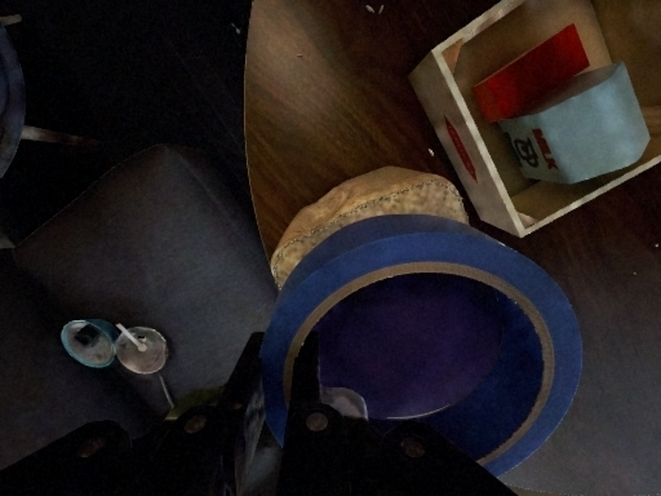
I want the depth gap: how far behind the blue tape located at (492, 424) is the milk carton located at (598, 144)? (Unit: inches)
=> 2.9 in.
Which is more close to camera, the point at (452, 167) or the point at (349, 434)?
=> The point at (349, 434).
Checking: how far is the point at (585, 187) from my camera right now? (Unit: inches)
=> 8.1 in.
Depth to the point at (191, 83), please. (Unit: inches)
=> 46.2 in.
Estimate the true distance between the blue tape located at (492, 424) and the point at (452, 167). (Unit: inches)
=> 7.8 in.
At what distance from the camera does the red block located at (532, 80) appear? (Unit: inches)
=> 8.2 in.
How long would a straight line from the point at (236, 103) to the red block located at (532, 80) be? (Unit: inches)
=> 46.5 in.
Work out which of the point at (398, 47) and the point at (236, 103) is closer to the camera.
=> The point at (398, 47).
